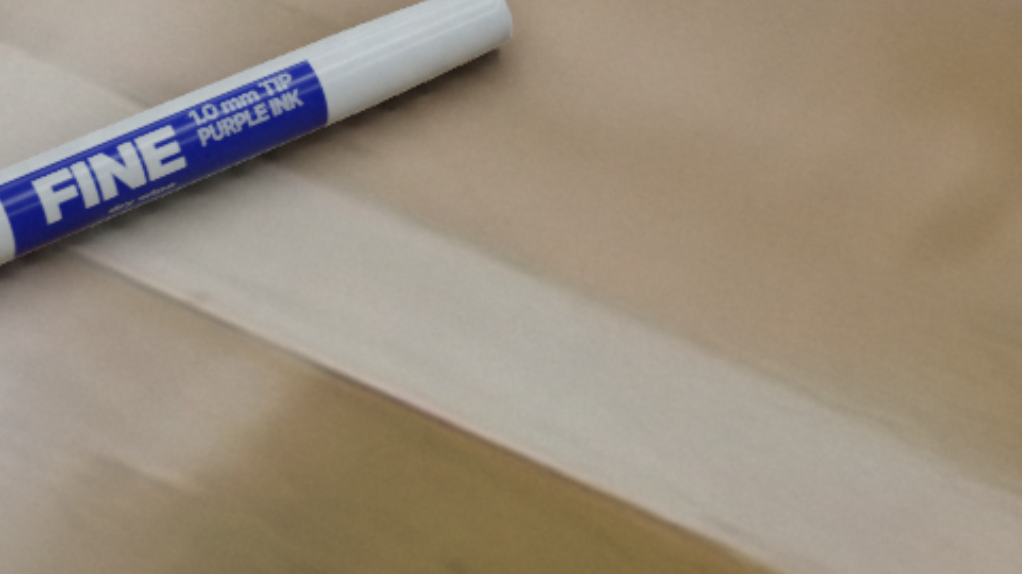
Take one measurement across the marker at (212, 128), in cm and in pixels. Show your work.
Physical size ≈ 1.1 cm
Edges: (196, 89), (229, 167)
Apparent size = √((229 - 196)² + (167 - 89)²) = 85 px
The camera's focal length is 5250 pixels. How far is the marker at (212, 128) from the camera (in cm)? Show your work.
Depth = focal length · physical size / apparent size = 5250 · 1.1 / 85 = 67.9 cm
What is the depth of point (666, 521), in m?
0.672
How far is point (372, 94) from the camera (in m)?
0.704
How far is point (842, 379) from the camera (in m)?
0.688
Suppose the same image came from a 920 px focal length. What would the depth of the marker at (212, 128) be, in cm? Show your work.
Depth = focal length · physical size / apparent size = 920 · 1.1 / 85 = 11.9 cm
